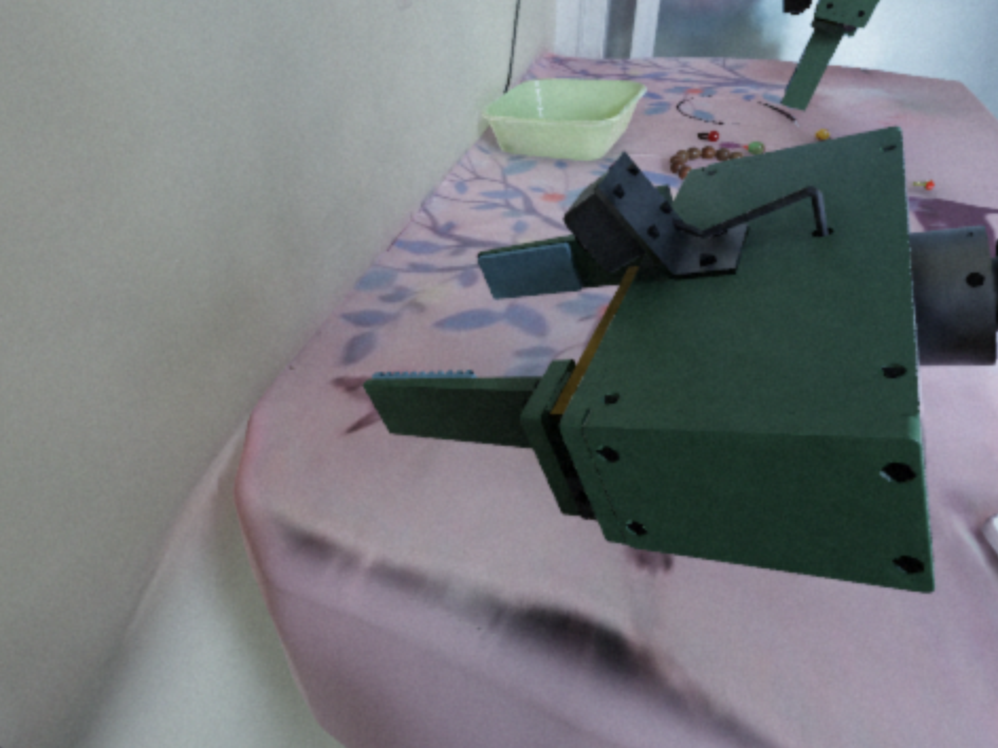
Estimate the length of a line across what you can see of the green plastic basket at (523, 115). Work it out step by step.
True size ≈ 18.8 cm
Edge pixels: (482, 115), (629, 121)
Size in pixels = sqrt((629 - 482)^2 + (121 - 115)^2) = 147 px
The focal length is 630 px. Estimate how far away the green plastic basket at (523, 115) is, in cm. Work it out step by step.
Distance = focal length * true size / size in pixels = 630 * 18.8 / 147 = 80.6 cm
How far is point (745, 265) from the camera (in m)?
0.178
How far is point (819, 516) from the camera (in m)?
0.129
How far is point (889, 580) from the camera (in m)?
0.130
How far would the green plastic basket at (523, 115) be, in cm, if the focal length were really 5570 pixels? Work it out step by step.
Distance = focal length * true size / size in pixels = 5570 * 18.8 / 147 = 712.4 cm
